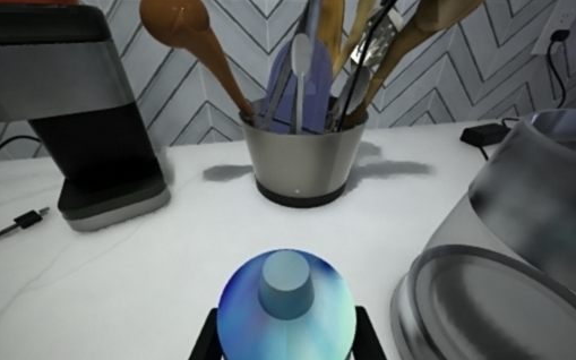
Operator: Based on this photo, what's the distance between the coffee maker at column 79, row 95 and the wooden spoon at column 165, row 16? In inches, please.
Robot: Approximately 5.2 inches.
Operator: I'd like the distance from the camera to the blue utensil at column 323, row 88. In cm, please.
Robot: I'd estimate 30.8 centimeters.
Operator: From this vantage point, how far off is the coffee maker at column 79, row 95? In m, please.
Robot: About 0.256 meters.
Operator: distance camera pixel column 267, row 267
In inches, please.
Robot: The camera is 3.5 inches from pixel column 267, row 267.
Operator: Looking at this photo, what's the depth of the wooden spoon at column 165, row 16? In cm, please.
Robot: Around 23.4 centimeters.
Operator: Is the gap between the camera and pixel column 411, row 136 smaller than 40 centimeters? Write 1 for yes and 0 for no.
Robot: 0
